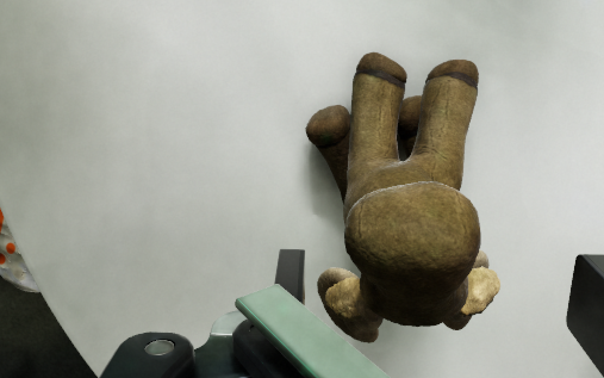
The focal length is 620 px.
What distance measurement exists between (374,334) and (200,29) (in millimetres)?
204

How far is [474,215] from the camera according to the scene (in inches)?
8.59

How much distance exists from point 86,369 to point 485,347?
1.497m

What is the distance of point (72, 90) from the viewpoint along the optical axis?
1.245ft

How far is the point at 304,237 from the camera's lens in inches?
16.00

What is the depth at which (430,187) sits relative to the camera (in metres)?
0.224

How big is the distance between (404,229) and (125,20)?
0.238 meters

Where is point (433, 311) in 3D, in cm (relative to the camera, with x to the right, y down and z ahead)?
(5.1, 4.7, 23.8)

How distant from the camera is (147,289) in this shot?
42.0cm

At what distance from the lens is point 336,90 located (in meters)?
0.376

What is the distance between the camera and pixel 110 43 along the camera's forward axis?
0.370m

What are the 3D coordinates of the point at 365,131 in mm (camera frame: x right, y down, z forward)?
(35, -32, 338)

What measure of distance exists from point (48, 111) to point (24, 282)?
1247 millimetres

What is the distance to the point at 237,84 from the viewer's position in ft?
1.235
